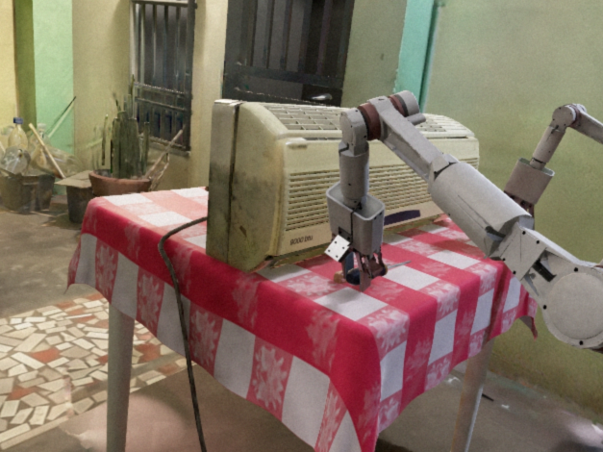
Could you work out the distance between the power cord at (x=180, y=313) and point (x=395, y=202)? About 499 millimeters.
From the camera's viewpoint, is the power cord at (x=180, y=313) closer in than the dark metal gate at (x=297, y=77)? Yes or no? yes
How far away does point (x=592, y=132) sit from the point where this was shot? Maybe 1131 millimeters.
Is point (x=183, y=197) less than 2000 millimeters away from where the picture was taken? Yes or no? yes
